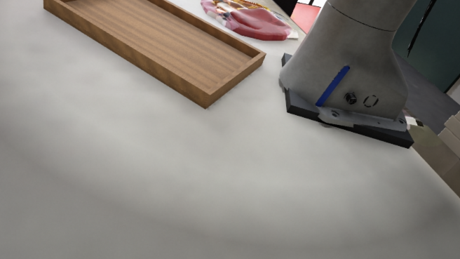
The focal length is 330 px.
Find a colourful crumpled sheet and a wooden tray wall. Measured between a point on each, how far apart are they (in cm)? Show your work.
Colourful crumpled sheet: pixel (223, 6), depth: about 72.1 cm
Wooden tray wall: pixel (178, 12), depth: about 62.0 cm
Difference in the image plane: about 9.6 cm
Depth difference = 72.1 - 62.0 = 10.1 cm
Total distance = sqrt(difference in the image plane^2 + depth difference^2) = sqrt(9.6^2 + 10.1^2) = 13.9 cm
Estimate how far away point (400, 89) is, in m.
0.489
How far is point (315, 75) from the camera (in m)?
0.488
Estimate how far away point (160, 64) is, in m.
0.448
